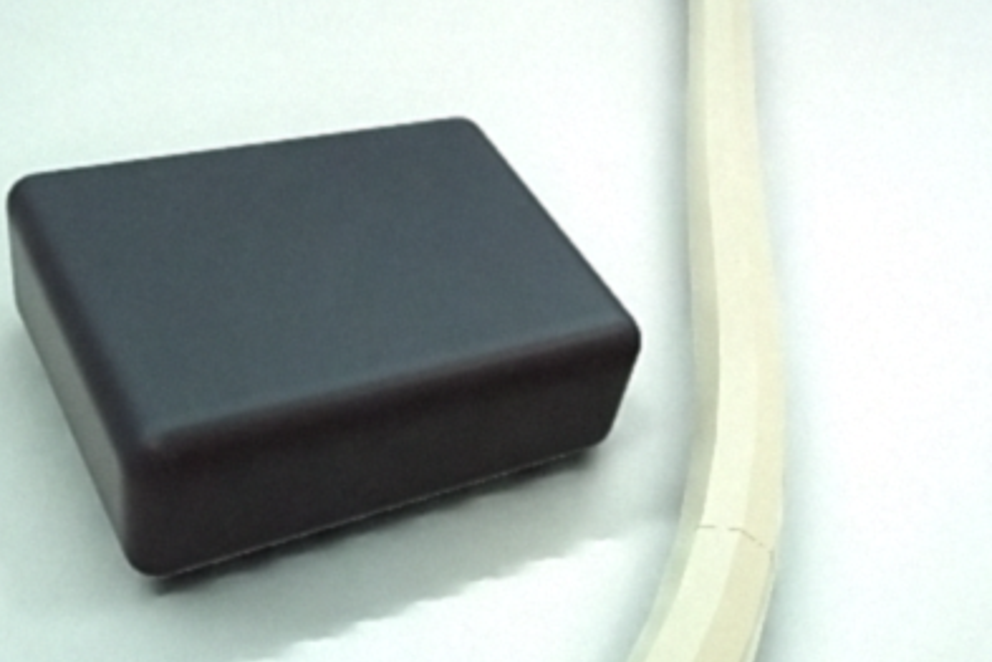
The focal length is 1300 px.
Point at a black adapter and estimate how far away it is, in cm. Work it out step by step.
Location: (324, 286)
Edge pixels: (53, 389), (565, 233)
Apparent size = √((565 − 53)² + (389 − 233)²) = 535 px
True size ≈ 4.8 cm
Depth = focal length × true size / apparent size = 1300 × 4.8 / 535 = 11.7 cm
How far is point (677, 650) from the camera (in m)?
0.104
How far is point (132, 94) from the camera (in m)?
0.154
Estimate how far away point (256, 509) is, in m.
0.106
